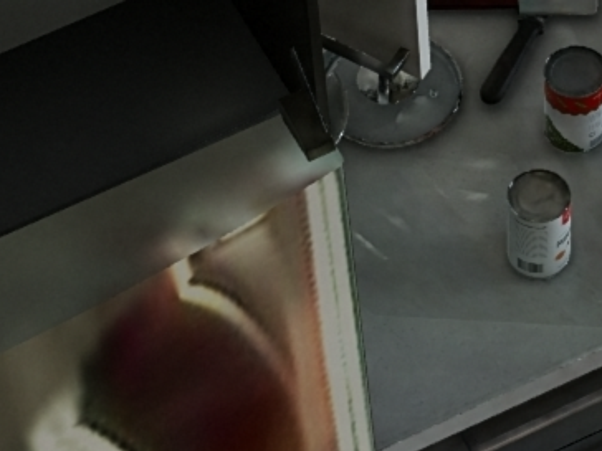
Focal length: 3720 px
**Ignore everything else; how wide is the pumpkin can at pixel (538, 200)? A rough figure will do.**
7 cm.

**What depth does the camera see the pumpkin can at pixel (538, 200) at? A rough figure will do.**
424 cm.

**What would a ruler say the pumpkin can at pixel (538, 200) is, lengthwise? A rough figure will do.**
13 cm.

